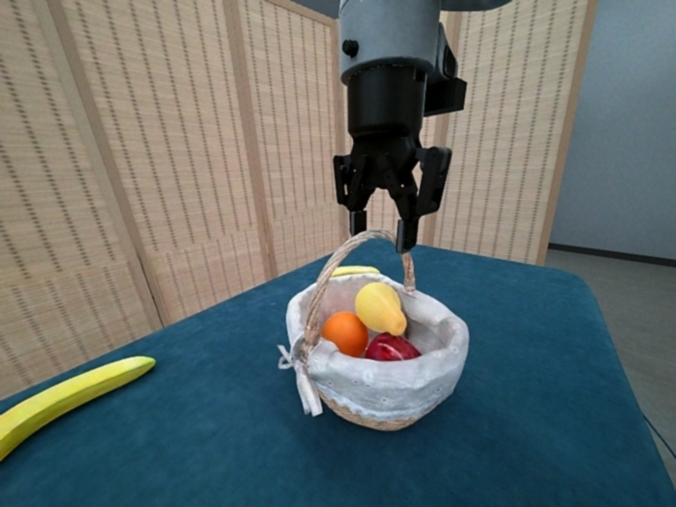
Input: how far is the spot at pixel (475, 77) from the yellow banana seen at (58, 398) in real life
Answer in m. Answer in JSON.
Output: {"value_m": 1.427}
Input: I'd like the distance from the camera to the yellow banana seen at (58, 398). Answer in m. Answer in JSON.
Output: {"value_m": 0.302}
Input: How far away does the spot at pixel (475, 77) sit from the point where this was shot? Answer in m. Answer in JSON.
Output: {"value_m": 0.944}
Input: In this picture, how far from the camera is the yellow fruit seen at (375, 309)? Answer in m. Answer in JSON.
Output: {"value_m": 0.328}
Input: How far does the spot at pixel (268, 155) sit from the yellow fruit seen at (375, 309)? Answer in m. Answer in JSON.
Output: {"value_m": 1.018}
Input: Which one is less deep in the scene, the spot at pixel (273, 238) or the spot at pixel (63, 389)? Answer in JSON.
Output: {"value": "spot at pixel (63, 389)"}
